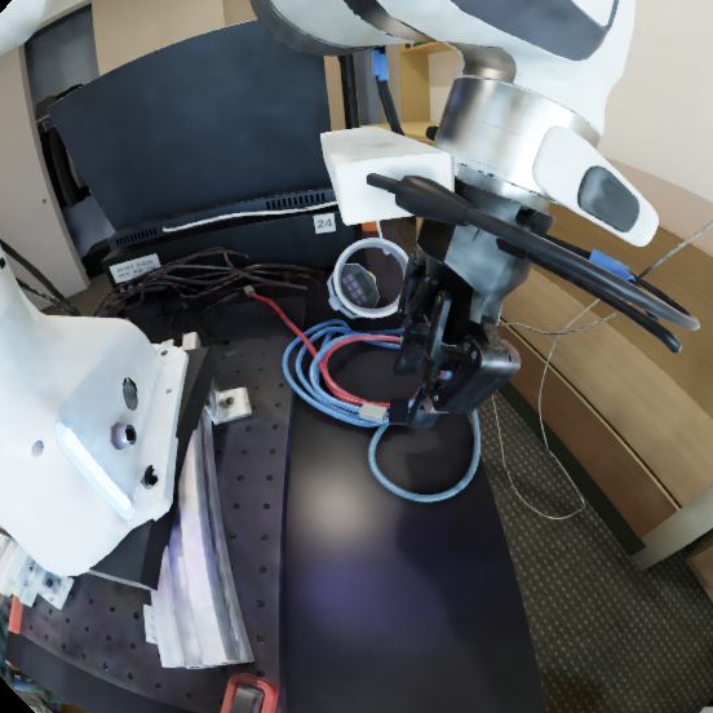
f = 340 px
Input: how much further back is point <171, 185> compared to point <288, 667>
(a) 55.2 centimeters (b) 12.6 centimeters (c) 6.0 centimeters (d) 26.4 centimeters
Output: (d) 26.4 centimeters
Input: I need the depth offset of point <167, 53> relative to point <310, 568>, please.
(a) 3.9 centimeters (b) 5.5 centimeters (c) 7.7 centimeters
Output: (a) 3.9 centimeters
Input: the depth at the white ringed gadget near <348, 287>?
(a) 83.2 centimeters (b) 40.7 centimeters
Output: (b) 40.7 centimeters
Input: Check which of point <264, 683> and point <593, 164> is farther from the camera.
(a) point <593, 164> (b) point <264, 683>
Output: (b) point <264, 683>
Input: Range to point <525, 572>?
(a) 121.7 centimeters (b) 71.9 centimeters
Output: (b) 71.9 centimeters
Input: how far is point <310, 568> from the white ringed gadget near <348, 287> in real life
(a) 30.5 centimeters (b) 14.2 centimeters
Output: (a) 30.5 centimeters
